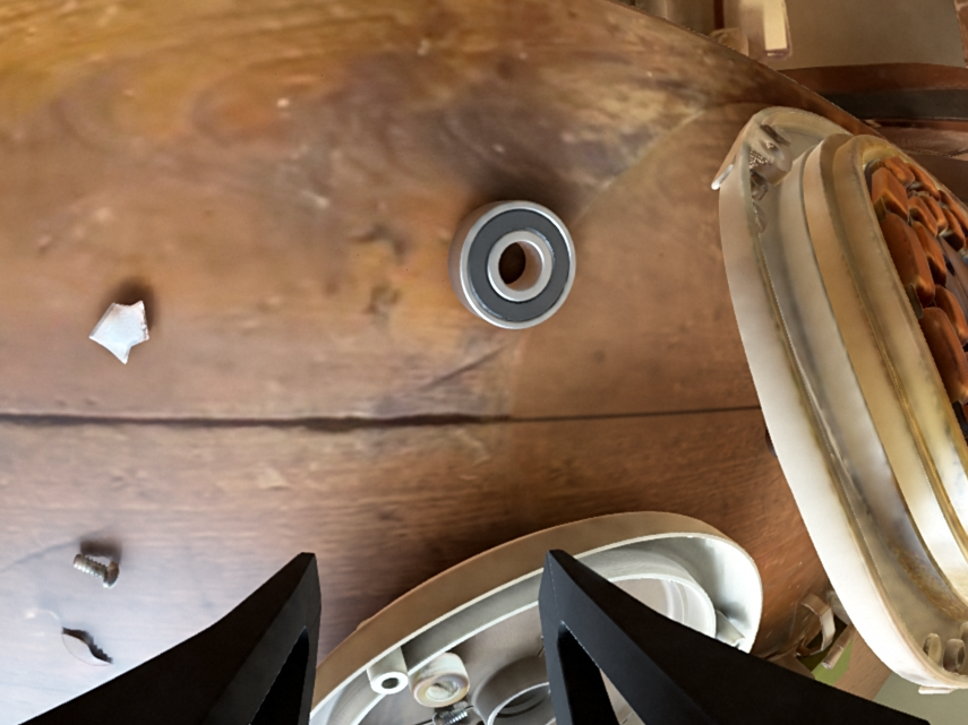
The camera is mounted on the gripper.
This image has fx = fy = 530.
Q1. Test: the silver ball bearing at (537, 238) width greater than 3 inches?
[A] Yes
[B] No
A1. [B] No

